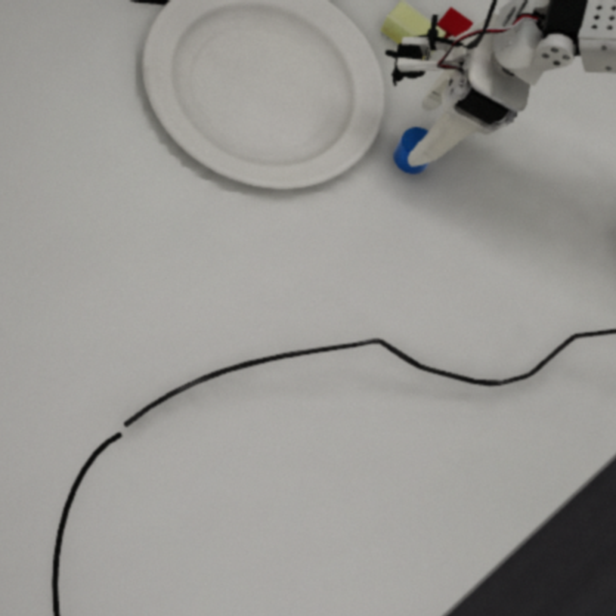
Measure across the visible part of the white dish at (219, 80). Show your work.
Physical size ≈ 17.0 cm
Opposite edges: (147, 94), (385, 94)
Size in pixels = 385 - 147 = 238 px
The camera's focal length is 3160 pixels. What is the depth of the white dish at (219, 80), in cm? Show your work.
Distance = focal length × physical size / size in pixels = 3160 × 17.0 / 238 = 225.7 cm
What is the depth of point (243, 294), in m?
2.119
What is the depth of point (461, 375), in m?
2.116
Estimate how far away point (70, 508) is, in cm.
201.1
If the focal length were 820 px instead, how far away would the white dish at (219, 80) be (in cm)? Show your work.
Distance = focal length × physical size / size in pixels = 820 × 17.0 / 238 = 58.6 cm
